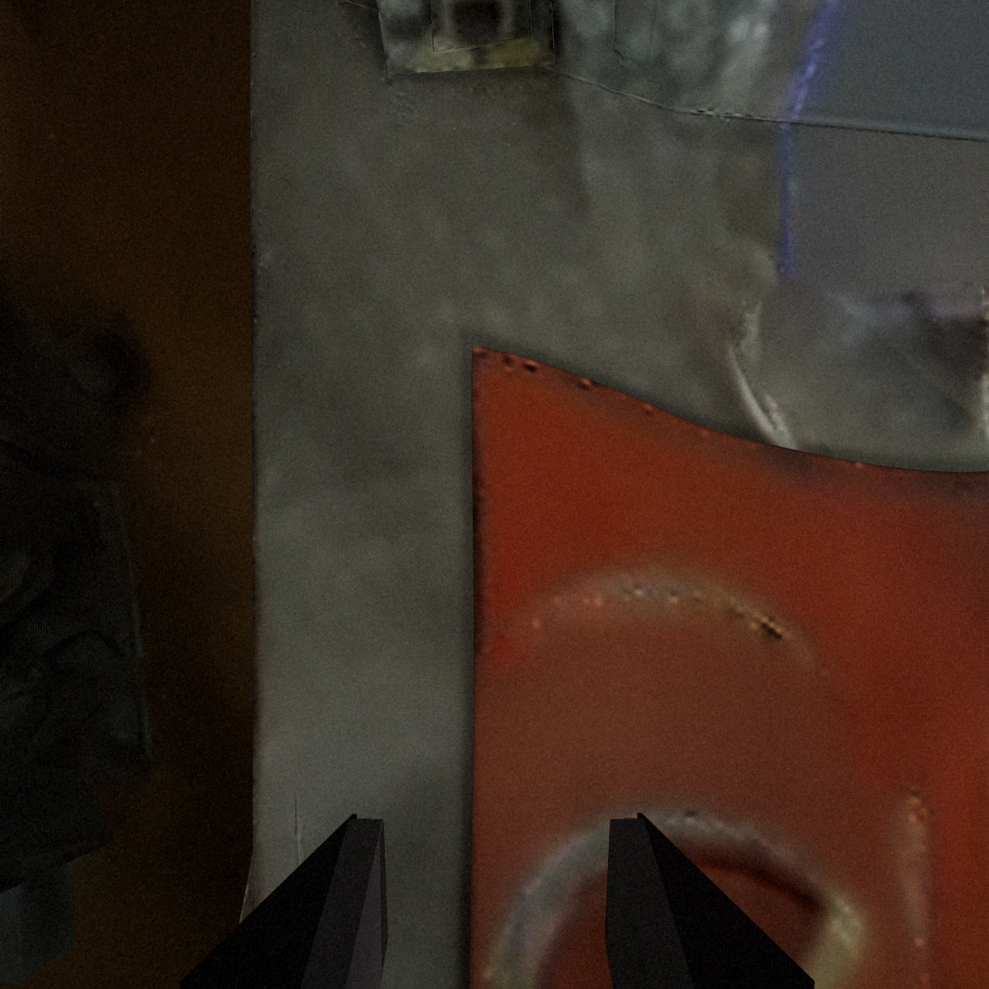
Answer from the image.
How big is the sideways gap from the hand to the spot at pixel x=968, y=572, and which way, in centimetres?
Answer: right by 11.0 cm
Work out how far left or right the spot at pixel x=906, y=566 is from the claw. I need it in centimetres.
Answer: right by 9.6 cm
How far is the spot at pixel x=864, y=893 from the end of the gripper fingers, in centimetres?
Answer: roughly 9.1 cm
How big a vertical shift, in the gripper frame, aims the gripper at the spot at pixel x=968, y=572, in centimetres?
Answer: up by 4.3 cm
Please estimate how far the spot at pixel x=968, y=572 lies ahead of the gripper tips along its pointing axis. I need it in centimetres.
Answer: roughly 4.8 cm
In the camera's picture, would you move the gripper up or down to point at the spot at pixel x=906, y=566?
Answer: up
What advance is still needed to bring the fingertips level with the spot at pixel x=906, y=566, in centimetres?
Answer: roughly 4.8 cm
